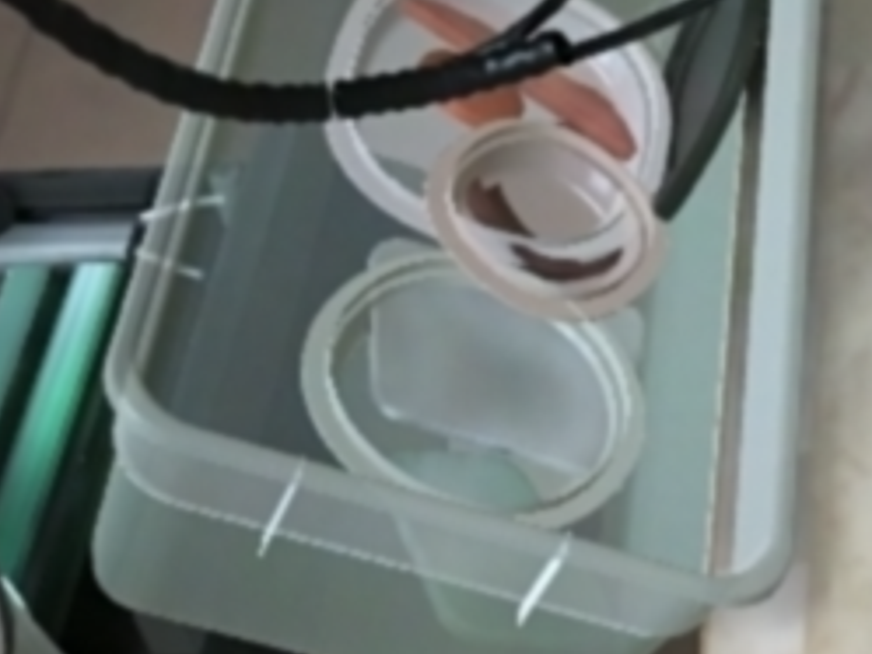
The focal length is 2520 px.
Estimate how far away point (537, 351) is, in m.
0.834
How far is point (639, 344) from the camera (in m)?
0.853
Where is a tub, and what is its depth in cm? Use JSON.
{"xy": [330, 327], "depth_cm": 80.2}
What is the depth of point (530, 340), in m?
0.836
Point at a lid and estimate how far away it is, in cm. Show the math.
Position in the image: (520, 400)
Opposite edges: (372, 334), (608, 407)
Size in pixels = √((608 - 372)² + (407 - 334)²) = 247 px
Physical size ≈ 8.1 cm
Distance from the camera = focal length × physical size / size in pixels = 2520 × 8.1 / 247 = 82.6 cm
